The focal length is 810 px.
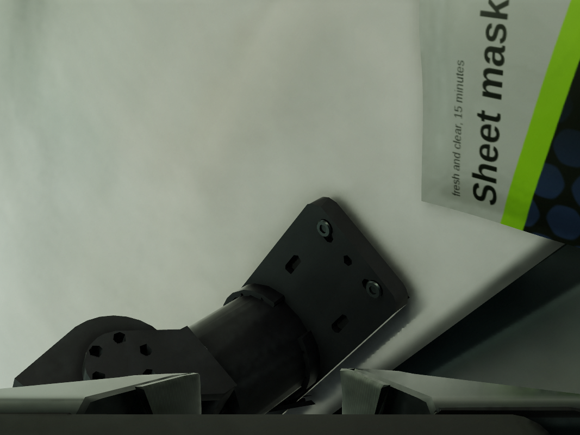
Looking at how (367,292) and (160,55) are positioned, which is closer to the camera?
(367,292)

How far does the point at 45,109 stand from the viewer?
581 mm

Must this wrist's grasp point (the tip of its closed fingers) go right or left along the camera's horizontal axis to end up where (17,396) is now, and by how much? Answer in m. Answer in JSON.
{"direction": "left", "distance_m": 0.028}

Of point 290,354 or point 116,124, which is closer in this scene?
point 290,354

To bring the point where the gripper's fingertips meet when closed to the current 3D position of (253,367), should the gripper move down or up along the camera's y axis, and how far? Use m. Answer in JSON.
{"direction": "down", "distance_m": 0.038}

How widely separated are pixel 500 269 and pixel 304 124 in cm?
12.2

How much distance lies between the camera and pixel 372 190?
395 millimetres

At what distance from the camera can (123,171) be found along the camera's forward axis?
0.54 metres

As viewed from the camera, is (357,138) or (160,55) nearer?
(357,138)

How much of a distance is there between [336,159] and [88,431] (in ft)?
1.08

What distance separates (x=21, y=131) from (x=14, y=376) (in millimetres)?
309

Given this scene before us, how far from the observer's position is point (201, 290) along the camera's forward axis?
0.53 metres

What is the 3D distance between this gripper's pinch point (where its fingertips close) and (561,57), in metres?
0.20

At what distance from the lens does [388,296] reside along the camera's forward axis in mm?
391

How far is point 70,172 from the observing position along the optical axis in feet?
1.93

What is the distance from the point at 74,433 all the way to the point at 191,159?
1.345 ft

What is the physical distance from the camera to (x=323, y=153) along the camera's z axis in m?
0.41

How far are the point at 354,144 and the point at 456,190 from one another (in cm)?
6.0

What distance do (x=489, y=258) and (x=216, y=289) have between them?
208mm

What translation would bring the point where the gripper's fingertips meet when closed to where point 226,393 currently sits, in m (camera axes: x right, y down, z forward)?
(-0.028, 0.046, 0.225)

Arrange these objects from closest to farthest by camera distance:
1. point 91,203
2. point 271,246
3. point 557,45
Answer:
point 557,45 < point 271,246 < point 91,203

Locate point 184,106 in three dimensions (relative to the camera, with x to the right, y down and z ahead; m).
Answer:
(-0.062, -0.065, 0.472)

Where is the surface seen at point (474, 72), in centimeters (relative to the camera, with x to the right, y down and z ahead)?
(7.5, -5.9, 32.7)

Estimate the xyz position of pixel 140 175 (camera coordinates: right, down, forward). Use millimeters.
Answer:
(-98, -27, 529)

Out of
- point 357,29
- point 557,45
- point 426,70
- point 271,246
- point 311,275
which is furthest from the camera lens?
point 271,246

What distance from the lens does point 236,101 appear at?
17.28 inches

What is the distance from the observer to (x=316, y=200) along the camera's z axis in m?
0.41
